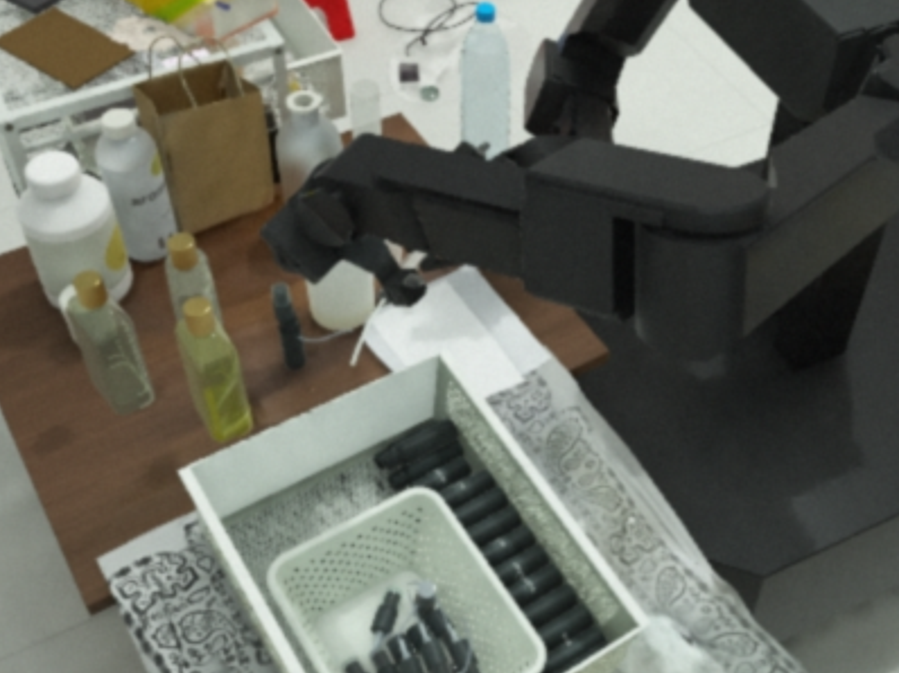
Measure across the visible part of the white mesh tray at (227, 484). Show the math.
True size ≈ 28.4 cm
Edge pixels: (269, 653), (555, 495)
Size in pixels = √((555 − 269)² + (653 − 495)²) = 327 px
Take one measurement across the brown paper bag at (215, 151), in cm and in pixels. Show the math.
True size ≈ 22.6 cm
Edge pixels: (177, 40), (239, 219)
Size in pixels = √((239 − 177)² + (219 − 40)²) = 189 px
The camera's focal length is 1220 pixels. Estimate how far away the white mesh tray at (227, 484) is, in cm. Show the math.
Depth = focal length × true size ÷ size in pixels = 1220 × 28.4 ÷ 327 = 106.0 cm
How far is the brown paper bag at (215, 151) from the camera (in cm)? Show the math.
Depth = focal length × true size ÷ size in pixels = 1220 × 22.6 ÷ 189 = 145.9 cm
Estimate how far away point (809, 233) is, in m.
0.838
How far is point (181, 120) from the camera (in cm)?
136.7
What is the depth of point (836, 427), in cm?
151.8
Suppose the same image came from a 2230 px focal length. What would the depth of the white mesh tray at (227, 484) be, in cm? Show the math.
Depth = focal length × true size ÷ size in pixels = 2230 × 28.4 ÷ 327 = 193.7 cm
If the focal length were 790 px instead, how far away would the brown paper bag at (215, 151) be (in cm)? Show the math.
Depth = focal length × true size ÷ size in pixels = 790 × 22.6 ÷ 189 = 94.5 cm
